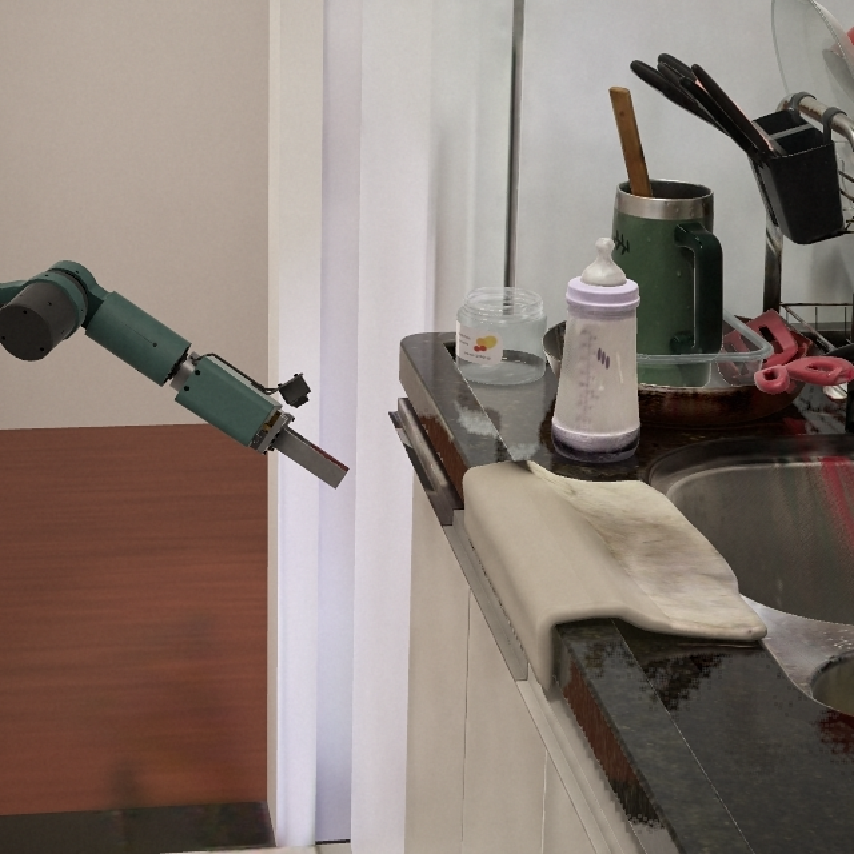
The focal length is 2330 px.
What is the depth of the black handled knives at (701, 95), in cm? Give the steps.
Actual size: about 13.1 cm
Edges: (657, 63), (779, 152)
Size in the image = sqrt((779 - 657)^2 + (152 - 63)^2) = 151 px
Depth = focal length * actual size / size in the image = 2330 * 13.1 / 151 = 202.1 cm
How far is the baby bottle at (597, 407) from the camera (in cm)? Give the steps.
Actual size: about 12.6 cm
Edges: (594, 462), (603, 312)
Size in the image = sqrt((603 - 594)^2 + (462 - 312)^2) = 150 px
Depth = focal length * actual size / size in the image = 2330 * 12.6 / 150 = 195.7 cm
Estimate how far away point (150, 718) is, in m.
3.497
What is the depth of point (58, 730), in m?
3.451
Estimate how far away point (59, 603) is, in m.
3.906
